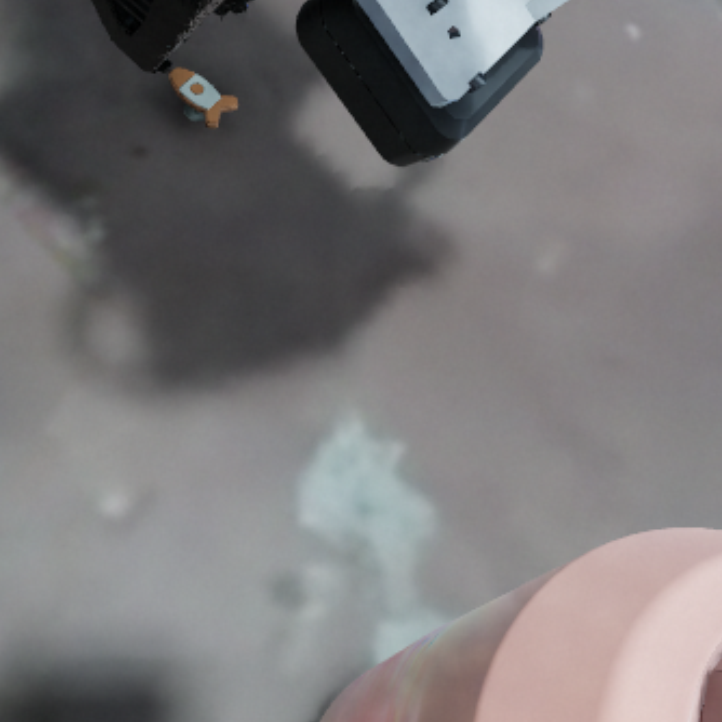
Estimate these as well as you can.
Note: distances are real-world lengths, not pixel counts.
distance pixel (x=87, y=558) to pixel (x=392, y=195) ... 15.3 cm.
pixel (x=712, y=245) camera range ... 38.3 cm.
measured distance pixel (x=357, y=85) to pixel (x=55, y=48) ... 16.5 cm.
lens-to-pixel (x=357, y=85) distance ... 22.7 cm.
